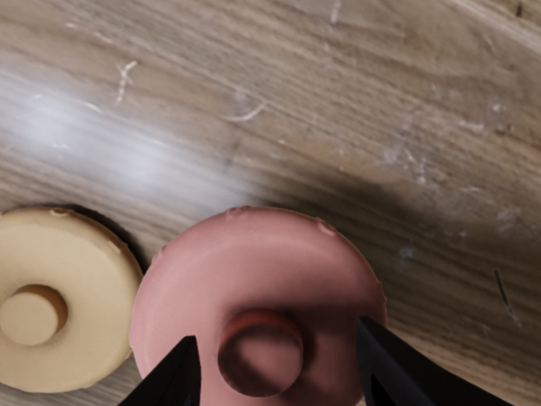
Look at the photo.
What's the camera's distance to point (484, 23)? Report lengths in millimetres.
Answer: 189mm
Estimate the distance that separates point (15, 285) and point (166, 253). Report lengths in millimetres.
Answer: 106mm
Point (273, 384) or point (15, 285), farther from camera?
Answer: point (15, 285)
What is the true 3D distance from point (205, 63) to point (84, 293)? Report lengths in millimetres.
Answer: 119mm
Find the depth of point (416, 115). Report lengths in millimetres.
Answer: 196mm
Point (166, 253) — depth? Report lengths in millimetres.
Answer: 126mm
